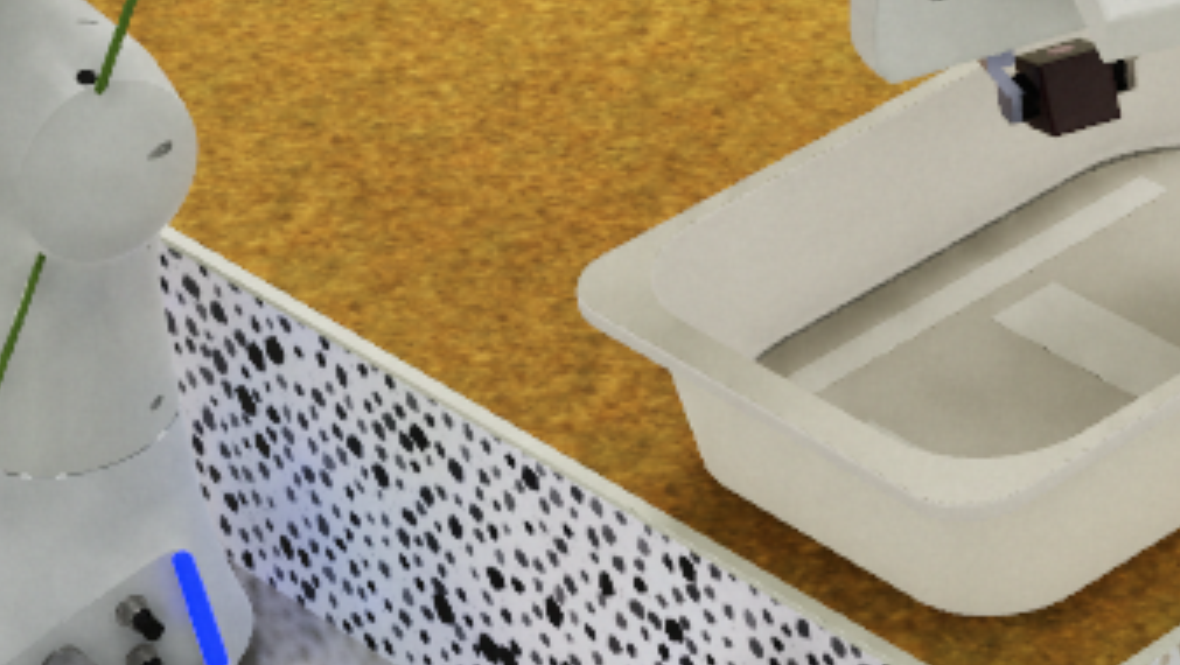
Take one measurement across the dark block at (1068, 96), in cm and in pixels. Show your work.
True span ≈ 4.5 cm
Opposite edges: (1058, 42), (1076, 132)
Span in the image = √((1076 - 1058)² + (132 - 42)²) = 92 px
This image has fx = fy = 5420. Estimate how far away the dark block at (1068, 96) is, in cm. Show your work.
Depth = focal length × true span / span in the image = 5420 × 4.5 / 92 = 265.1 cm
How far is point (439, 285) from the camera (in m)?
2.702
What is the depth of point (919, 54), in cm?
250.9
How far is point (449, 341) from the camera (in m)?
2.659
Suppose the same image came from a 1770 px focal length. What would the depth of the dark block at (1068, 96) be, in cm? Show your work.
Depth = focal length × true span / span in the image = 1770 × 4.5 / 92 = 86.6 cm
